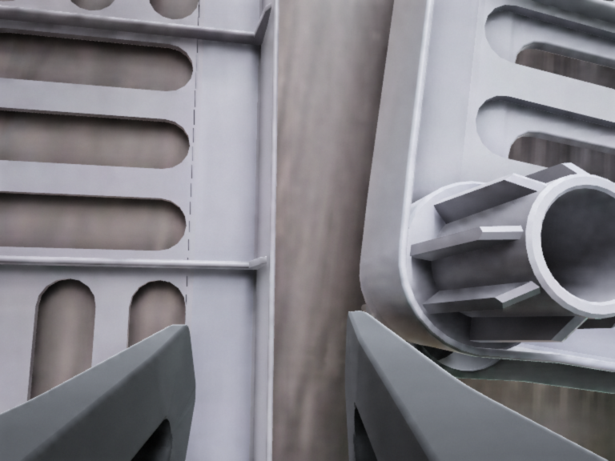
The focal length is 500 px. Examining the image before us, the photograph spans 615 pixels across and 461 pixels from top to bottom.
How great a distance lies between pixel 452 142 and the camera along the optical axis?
9.1 cm

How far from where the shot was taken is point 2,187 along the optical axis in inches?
4.37

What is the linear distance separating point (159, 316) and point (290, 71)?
70 millimetres

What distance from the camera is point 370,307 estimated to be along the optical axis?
0.275 feet

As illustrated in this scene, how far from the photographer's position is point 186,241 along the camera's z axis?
0.116m

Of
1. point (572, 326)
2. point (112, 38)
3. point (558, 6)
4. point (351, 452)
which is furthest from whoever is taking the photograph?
point (112, 38)

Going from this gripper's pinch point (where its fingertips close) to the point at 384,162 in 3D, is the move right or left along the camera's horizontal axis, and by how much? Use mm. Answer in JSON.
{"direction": "right", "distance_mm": 19}

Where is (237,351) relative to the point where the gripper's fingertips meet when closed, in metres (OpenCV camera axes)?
(-0.010, 0.008, 0.034)

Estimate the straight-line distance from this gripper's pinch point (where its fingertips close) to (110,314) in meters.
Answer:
0.048

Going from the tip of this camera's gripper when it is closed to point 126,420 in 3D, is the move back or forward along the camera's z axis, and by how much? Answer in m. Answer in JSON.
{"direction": "back", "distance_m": 0.028}

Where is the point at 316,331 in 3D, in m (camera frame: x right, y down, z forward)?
(0.002, 0.025, 0.122)

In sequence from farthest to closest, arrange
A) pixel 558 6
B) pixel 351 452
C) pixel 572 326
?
pixel 558 6, pixel 351 452, pixel 572 326

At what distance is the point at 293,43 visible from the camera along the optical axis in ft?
0.436

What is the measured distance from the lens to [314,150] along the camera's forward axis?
129mm

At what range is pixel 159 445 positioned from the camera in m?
0.069

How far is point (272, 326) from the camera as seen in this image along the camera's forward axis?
0.323 feet

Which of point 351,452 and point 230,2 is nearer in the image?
point 351,452

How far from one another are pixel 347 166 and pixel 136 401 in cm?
8.7

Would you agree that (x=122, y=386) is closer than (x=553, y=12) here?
Yes

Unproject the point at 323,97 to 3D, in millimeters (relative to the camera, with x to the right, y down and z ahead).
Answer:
(4, -35, 132)

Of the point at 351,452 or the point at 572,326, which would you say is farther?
the point at 351,452

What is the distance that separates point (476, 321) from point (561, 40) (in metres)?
0.069

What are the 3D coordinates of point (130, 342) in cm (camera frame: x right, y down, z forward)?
(-4.0, 2.5, 11.4)

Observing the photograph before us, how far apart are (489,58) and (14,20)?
10.7 centimetres

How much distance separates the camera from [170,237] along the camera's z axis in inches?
4.69

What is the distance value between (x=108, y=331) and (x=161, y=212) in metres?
0.030
